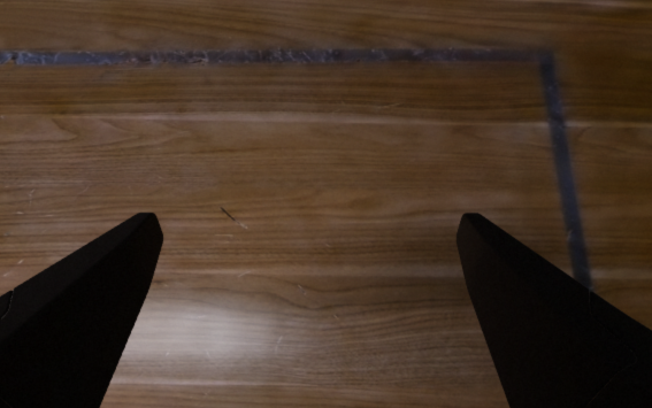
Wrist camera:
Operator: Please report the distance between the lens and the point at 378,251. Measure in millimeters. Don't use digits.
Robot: Three hundred eighty-one millimetres.
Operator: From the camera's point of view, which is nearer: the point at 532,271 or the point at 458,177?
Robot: The point at 532,271.
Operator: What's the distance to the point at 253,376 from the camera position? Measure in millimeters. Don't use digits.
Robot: Three hundred fifty-two millimetres.
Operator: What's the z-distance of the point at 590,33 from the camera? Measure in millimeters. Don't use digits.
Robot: Four hundred forty-three millimetres.
